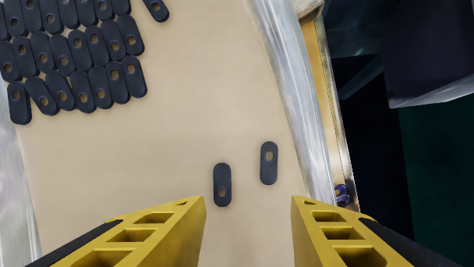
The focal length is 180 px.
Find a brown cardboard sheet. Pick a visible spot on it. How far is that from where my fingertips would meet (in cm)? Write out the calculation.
Where the fingertips would meet: at (247, 202), depth: about 9.6 cm
Brown cardboard sheet: at (212, 43), depth: about 21.5 cm
Ahead = object depth - fingertip depth = 21.5 - 9.6 = 11.9 cm
Right of the fingertips: about -5.1 cm
Down from the fingertips: about -15.6 cm
Straight-line distance = sqrt(ahead^2 + right^2 + down^2) = sqrt(11.9^2 + (-5.1)^2 + (-15.6)^2) = 20.3 cm
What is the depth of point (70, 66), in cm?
20.7
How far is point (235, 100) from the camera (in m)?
0.212
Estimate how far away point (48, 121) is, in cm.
21.0
